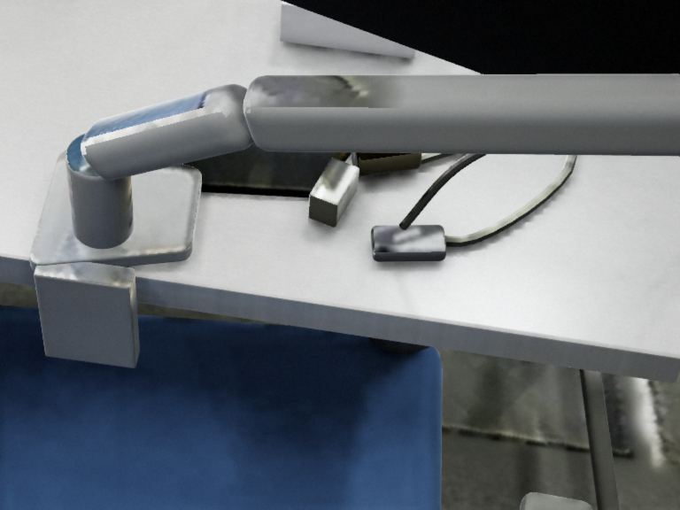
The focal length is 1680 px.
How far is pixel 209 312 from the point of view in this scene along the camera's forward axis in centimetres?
105.9

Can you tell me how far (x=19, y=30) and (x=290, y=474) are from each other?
39.5 cm

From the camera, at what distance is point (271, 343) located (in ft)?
4.488

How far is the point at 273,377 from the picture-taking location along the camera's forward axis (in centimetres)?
134.8

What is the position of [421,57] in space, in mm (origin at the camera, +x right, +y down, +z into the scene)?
(56, -138, 1171)

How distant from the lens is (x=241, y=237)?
1.064m

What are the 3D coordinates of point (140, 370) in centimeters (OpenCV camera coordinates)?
(-16.0, 9.2, 134.5)

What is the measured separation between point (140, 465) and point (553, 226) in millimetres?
400

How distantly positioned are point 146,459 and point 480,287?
0.367 meters

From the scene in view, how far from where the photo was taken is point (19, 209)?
42.03 inches

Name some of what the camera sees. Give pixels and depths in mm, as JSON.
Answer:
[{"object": "silver rounded block", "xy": [387, 243], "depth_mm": 1052}, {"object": "silver rectangular block", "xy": [325, 195], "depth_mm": 1057}]

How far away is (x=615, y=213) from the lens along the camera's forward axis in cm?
109.4

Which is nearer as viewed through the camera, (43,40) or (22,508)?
(43,40)

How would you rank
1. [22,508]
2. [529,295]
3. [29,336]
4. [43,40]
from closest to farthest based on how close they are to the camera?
[529,295] → [43,40] → [22,508] → [29,336]

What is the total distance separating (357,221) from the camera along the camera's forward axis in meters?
1.077

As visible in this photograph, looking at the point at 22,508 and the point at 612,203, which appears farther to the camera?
the point at 22,508

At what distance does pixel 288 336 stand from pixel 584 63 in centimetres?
51.6

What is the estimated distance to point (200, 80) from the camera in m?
1.145
